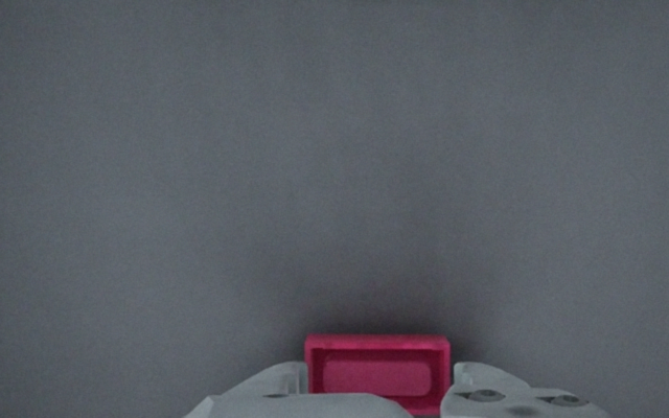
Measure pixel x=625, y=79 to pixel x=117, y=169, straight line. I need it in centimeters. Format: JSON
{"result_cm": 11.0}
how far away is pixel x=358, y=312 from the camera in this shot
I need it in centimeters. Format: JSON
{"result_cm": 16.7}
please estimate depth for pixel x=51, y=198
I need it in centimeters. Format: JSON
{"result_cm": 15.9}
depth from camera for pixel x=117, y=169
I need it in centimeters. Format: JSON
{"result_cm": 15.6}
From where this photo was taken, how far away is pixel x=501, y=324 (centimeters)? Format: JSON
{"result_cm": 16.7}
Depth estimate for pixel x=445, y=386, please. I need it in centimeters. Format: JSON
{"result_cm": 15.7}
